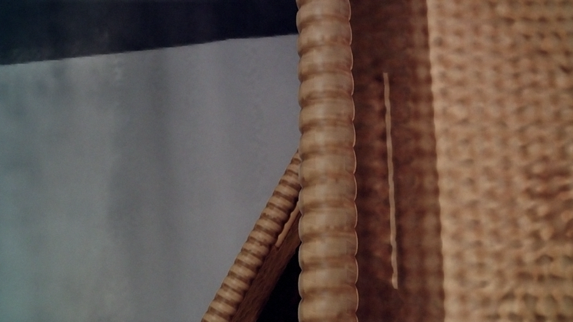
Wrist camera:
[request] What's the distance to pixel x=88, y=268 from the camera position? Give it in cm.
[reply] 41.0 cm.
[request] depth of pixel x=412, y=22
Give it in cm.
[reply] 30.3 cm.
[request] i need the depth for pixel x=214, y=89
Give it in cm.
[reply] 43.8 cm.
